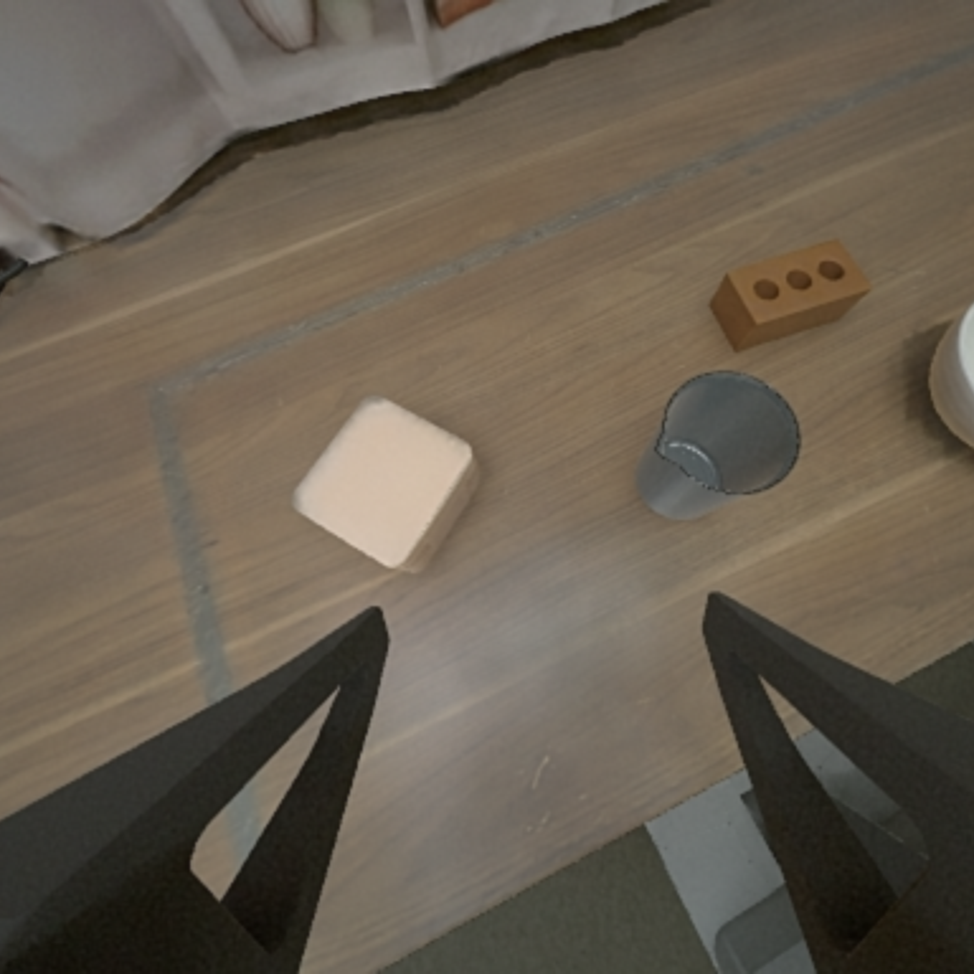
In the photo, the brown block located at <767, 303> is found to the right of the gripper.
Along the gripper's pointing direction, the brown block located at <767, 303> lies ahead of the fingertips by 26.9 cm.
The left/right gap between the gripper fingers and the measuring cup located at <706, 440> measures 12.9 cm to the right.
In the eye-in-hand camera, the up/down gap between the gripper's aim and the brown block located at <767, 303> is 7.1 cm up.
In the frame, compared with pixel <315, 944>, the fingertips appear higher.
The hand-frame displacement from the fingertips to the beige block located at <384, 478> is 10.5 cm to the left, 3.3 cm down and 15.8 cm forward.
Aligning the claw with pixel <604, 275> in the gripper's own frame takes 6.1 cm to the right and 9.2 cm up.
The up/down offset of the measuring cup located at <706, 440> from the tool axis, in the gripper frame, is 2.3 cm down.
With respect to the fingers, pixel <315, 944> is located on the left.
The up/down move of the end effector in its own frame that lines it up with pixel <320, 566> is 11.1 cm down.
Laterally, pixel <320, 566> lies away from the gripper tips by 16.8 cm to the left.
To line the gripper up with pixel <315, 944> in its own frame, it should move 13.4 cm to the left and 27.7 cm down.
